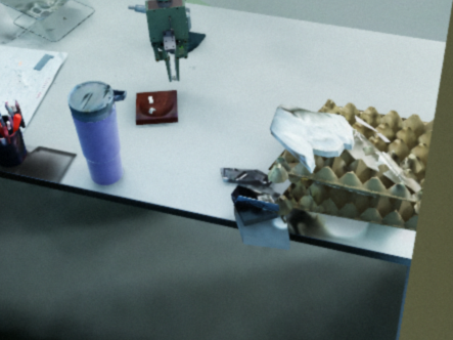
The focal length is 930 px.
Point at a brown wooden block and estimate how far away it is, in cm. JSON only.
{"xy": [163, 101], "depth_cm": 230.8}
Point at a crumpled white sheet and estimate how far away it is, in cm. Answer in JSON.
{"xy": [300, 139], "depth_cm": 191.6}
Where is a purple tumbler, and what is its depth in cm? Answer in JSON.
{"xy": [104, 129], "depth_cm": 201.6}
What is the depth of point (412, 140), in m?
2.008
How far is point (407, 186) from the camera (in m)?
1.901
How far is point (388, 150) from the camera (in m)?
1.992
